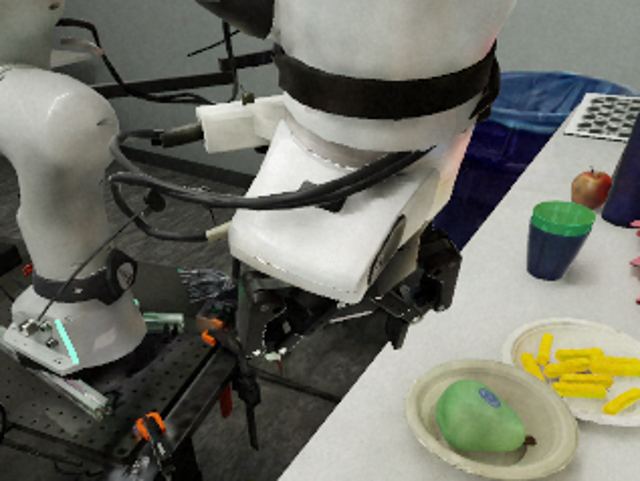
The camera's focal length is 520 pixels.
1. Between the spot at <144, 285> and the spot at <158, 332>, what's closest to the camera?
the spot at <158, 332>
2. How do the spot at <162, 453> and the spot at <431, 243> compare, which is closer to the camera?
the spot at <431, 243>
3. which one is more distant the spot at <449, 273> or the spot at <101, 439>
the spot at <101, 439>
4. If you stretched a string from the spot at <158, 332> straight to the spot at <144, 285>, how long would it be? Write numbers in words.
one hundred ninety-four millimetres
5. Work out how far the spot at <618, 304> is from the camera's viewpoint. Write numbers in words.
seven hundred twenty-six millimetres
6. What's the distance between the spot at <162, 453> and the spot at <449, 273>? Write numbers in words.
four hundred thirty-six millimetres
